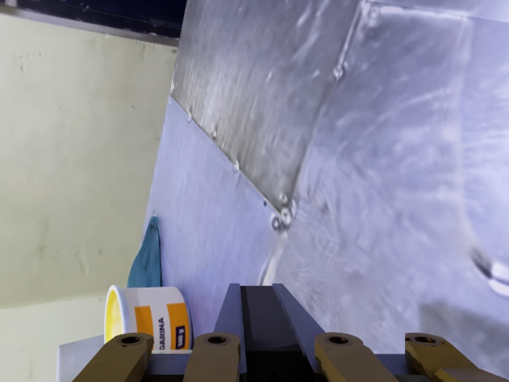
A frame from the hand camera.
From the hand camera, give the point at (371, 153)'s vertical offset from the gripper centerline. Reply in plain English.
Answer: Roughly 7.6cm up.
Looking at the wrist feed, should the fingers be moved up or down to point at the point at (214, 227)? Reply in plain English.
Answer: Go up to aim at the point at (214, 227).
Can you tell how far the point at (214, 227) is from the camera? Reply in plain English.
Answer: Its depth is about 42.3cm.
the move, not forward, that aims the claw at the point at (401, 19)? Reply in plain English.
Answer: Shift it 9.2cm right and 15.3cm up.
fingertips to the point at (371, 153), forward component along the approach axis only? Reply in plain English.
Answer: Approx. 7.5cm.
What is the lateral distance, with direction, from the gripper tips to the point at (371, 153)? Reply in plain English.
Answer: About 7.9cm right.
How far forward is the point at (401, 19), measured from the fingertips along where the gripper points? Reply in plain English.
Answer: Looks like 5.0cm.
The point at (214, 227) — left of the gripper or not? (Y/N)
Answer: Y
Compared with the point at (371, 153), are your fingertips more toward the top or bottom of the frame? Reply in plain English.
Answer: The fingertips are nearer the bottom of the frame than the point at (371, 153).
